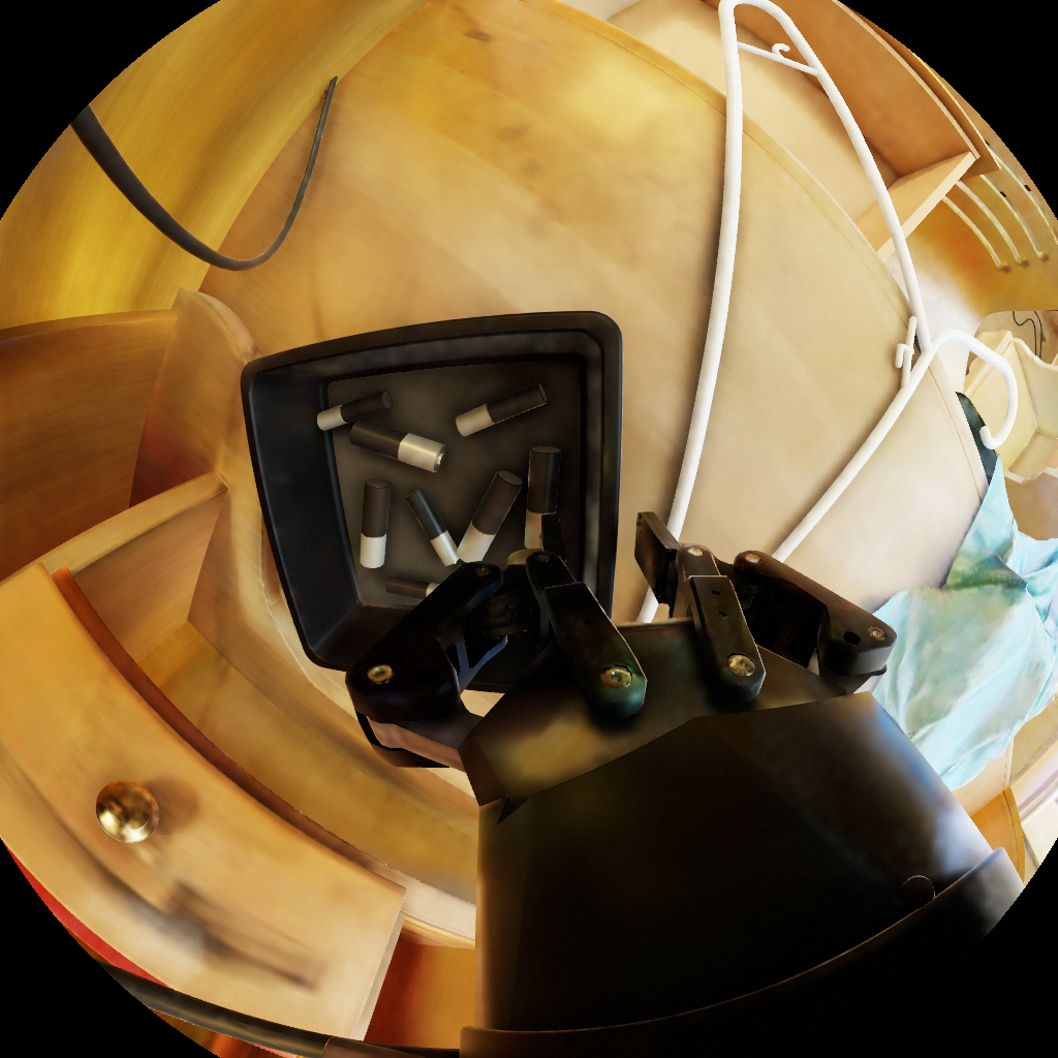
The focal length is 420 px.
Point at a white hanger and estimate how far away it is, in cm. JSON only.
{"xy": [728, 236], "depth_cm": 14.3}
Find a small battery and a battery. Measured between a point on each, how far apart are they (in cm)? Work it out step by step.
Small battery: at (433, 529), depth: about 21.5 cm
Battery: at (373, 526), depth: about 21.6 cm
Difference across the image: about 3.4 cm
Depth difference = 21.6 - 21.5 = 0.1 cm
Straight-line distance = sqrt(difference across the image^2 + depth difference^2) = sqrt(3.4^2 + 0.1^2) = 3.4 cm
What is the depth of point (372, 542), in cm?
22.0
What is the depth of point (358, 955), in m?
0.086
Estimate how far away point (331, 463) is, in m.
0.219
